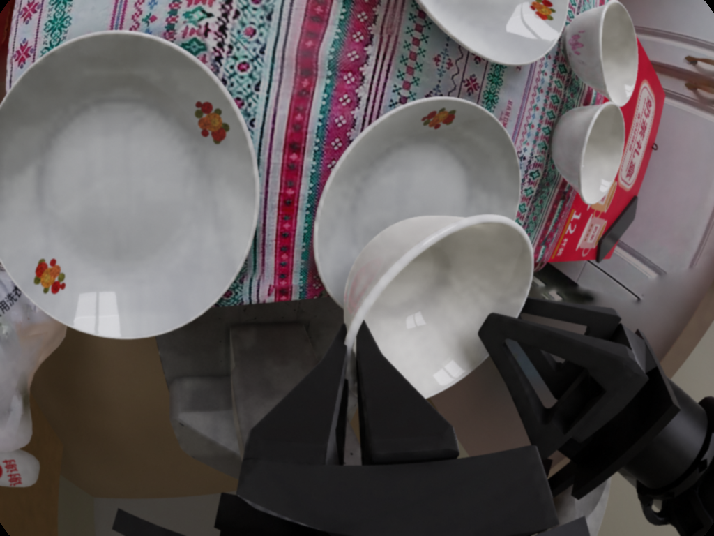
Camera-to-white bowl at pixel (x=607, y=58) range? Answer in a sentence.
Its depth is about 0.189 m.
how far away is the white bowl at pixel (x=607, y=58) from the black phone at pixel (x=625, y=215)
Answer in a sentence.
The distance is about 0.382 m.
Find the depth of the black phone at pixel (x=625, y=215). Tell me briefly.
Estimated at 0.433 m.
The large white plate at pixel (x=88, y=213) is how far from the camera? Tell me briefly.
Roughly 0.129 m from the viewpoint.
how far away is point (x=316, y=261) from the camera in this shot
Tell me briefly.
Maybe 0.182 m.
